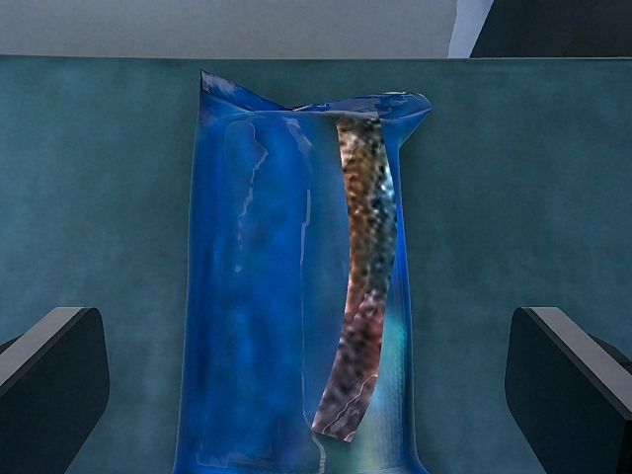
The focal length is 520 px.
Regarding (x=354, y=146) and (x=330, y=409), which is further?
(x=354, y=146)

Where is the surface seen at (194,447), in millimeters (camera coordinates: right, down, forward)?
(-23, 40, 99)

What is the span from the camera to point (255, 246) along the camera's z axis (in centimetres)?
10.6

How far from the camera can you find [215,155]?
118 millimetres

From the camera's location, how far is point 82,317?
0.304ft

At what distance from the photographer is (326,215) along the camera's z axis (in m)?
0.11

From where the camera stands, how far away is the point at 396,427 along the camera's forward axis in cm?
10.0

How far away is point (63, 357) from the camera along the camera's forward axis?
0.281 feet

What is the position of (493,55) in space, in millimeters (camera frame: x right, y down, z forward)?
(146, -149, 431)

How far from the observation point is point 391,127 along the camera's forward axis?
127 millimetres

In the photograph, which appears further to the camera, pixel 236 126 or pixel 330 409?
pixel 236 126

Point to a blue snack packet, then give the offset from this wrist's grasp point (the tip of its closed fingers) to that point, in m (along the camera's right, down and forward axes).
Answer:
(325, 317), offset (0.004, -0.006, -0.004)

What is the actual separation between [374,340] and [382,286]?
0.01 metres

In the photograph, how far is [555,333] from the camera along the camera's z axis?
0.283ft

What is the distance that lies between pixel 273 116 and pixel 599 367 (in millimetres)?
79

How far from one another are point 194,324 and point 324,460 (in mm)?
38

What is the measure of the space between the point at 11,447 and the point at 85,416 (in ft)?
0.07
